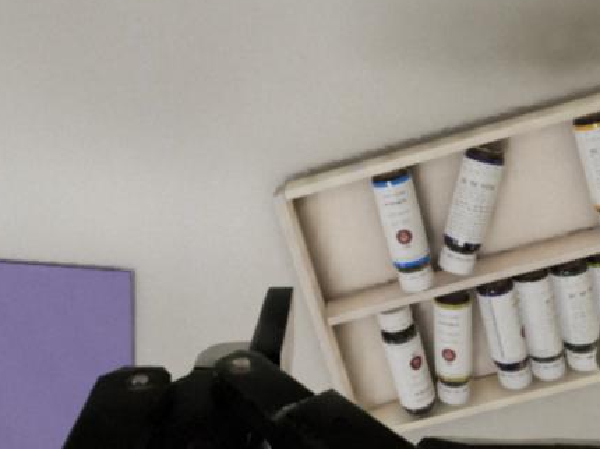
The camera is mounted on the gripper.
Tell me which of the point at (194, 28) and the point at (151, 299) sits nearer to the lens.
Answer:
point at (194, 28)
Say the depth of the white bottle at pixel (470, 179). Give it in millimetres. Just the number.
Answer:
324
Tell me the distance from the viewpoint to the point at (494, 28). Give it in millimetres. Just the number.
Answer:
320
